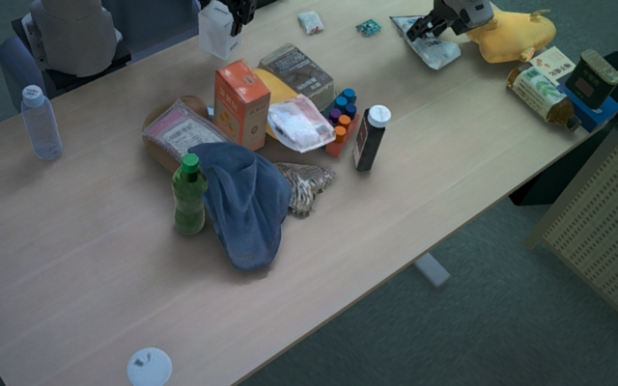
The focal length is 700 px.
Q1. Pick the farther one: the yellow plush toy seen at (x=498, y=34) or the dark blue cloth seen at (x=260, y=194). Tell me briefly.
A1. The yellow plush toy, by depth.

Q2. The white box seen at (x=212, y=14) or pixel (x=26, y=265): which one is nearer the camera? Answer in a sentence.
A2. Pixel (x=26, y=265) is closest.

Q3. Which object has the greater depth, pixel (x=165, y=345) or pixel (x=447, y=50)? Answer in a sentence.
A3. Pixel (x=447, y=50) is deeper.

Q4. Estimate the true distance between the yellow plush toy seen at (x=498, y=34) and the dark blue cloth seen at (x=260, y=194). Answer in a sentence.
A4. That's roughly 2.3 feet.

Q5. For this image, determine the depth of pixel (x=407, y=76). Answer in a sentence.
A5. It's roughly 5.2 feet from the lens.

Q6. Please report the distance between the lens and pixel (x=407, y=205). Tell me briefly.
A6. 4.6 feet from the camera.

